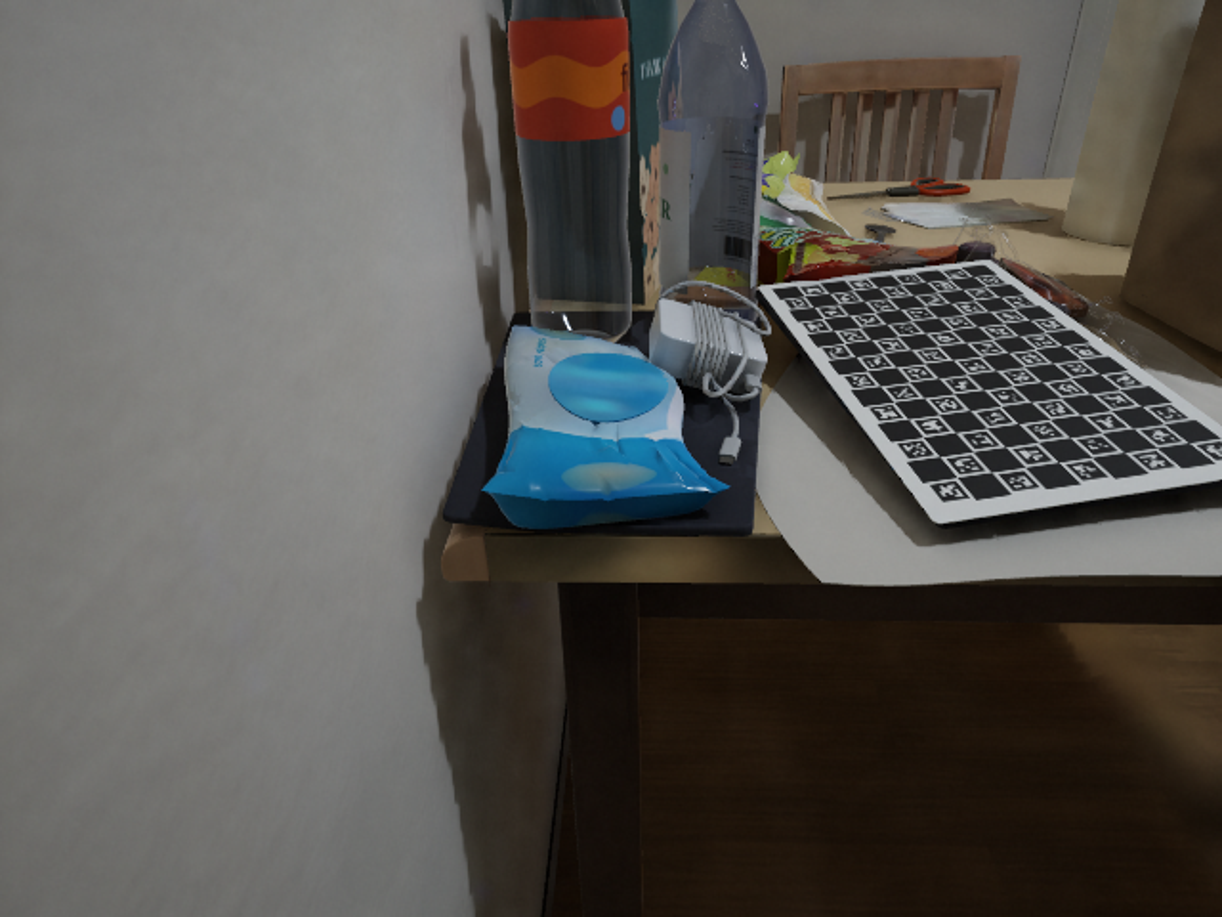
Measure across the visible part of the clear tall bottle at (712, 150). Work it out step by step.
True span ~ 7.7 cm
Opposite edges: (658, 147), (763, 153)
Span in the image = sqrt((763 - 658)**2 + (153 - 147)**2) = 105 px
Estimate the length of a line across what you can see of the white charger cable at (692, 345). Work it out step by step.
True span ~ 8.7 cm
Opposite edges: (649, 334), (765, 365)
Span in the image = sqrt((765 - 649)**2 + (365 - 334)**2) = 120 px
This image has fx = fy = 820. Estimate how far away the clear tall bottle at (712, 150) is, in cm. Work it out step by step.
Depth = focal length * true span / span in the image = 820 * 7.7 / 105 = 60.1 cm
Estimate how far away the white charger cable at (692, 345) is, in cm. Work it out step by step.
Depth = focal length * true span / span in the image = 820 * 8.7 / 120 = 59.4 cm
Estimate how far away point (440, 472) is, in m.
0.514
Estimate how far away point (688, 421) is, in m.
0.548
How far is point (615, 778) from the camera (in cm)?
59.3
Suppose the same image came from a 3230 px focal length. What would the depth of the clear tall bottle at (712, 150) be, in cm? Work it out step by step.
Depth = focal length * true span / span in the image = 3230 * 7.7 / 105 = 236.9 cm
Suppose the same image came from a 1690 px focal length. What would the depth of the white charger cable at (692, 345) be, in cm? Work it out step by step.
Depth = focal length * true span / span in the image = 1690 * 8.7 / 120 = 122.5 cm
